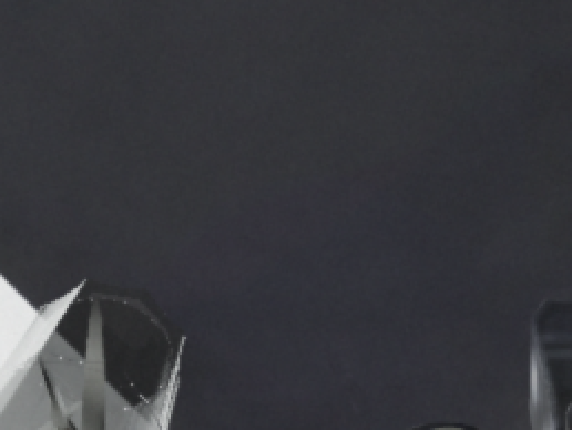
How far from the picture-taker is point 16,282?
52.2 centimetres

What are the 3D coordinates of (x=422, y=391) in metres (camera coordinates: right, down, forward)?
(0.055, 0.072, 0.526)

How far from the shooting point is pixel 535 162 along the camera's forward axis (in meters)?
0.476

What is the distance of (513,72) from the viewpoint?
1.515ft

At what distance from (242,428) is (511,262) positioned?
134mm

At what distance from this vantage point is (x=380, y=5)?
18.01 inches

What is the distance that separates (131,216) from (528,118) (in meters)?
0.155

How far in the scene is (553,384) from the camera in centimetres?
13.8

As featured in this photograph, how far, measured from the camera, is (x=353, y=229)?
49.1 cm

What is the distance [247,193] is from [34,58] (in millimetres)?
90

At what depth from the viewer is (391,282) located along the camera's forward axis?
19.72 inches

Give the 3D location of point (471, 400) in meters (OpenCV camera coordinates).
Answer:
(0.076, 0.076, 0.526)

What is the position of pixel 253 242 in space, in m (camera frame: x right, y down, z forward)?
(-0.012, 0.011, 0.500)

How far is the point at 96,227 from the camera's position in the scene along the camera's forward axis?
0.507 meters

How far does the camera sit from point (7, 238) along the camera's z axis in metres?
0.513
